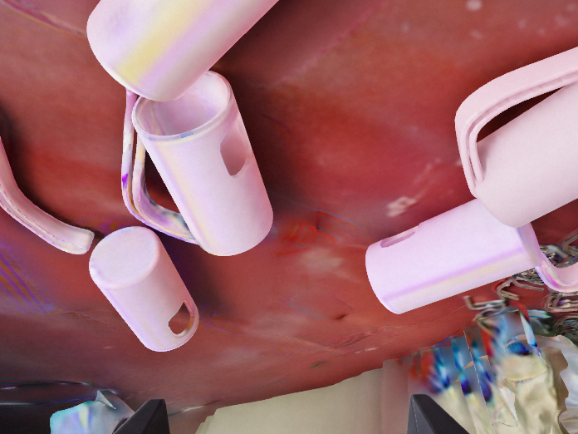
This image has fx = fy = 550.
- Which one is more in the foreground, the spot at (316, 397) or the spot at (484, 94)?
- The spot at (484, 94)
- depth of the spot at (416, 359) relative to the spot at (521, 182), how much more
- 15.0 centimeters
- distance camera the pink hollow cylinder at (214, 166)
- 16.2 centimeters
- how far past the spot at (551, 159) is the spot at (260, 402), depth-wise
- 22.6 centimeters
- What distance separates the spot at (541, 387) from the camera?
- 25.3 centimeters
